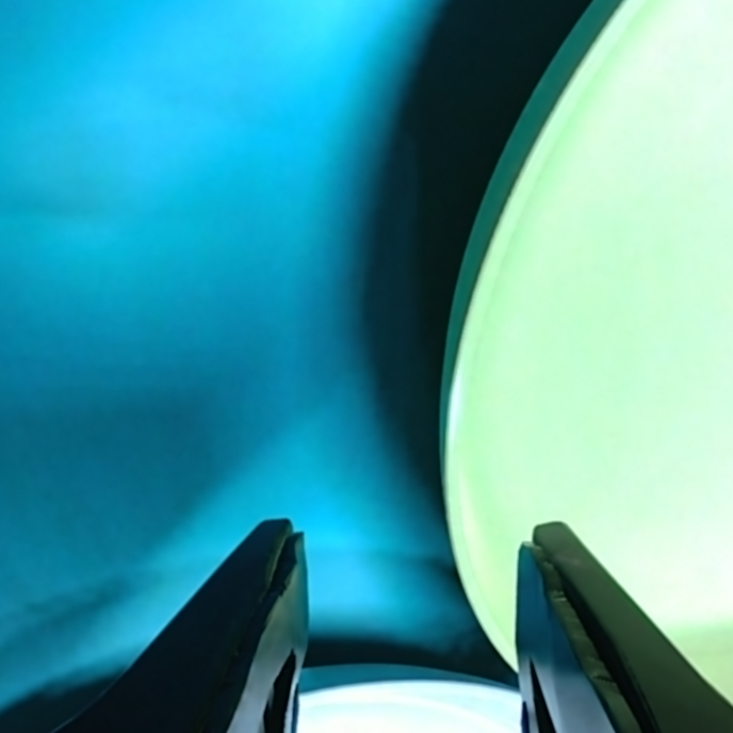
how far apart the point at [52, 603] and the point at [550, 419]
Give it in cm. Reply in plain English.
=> The 3D distance between the point at [52, 603] and the point at [550, 419] comes to 9 centimetres.
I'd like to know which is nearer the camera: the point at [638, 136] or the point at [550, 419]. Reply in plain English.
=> For the point at [638, 136] versus the point at [550, 419], closer to the camera is the point at [638, 136].
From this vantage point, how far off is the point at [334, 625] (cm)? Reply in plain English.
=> In this image, the depth of the point at [334, 625] is roughly 17 centimetres.
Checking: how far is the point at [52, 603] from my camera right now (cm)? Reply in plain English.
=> The camera depth at the point at [52, 603] is 14 centimetres.
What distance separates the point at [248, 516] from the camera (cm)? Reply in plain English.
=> The range from the camera to the point at [248, 516] is 15 centimetres.
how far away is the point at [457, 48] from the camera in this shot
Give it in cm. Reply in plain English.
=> The point at [457, 48] is at a depth of 13 centimetres.
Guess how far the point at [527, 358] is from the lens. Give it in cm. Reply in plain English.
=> Relative to the camera, the point at [527, 358] sits at a depth of 15 centimetres.
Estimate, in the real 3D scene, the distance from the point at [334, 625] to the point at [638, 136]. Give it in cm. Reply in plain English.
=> A straight line from the point at [334, 625] to the point at [638, 136] would be 10 centimetres long.
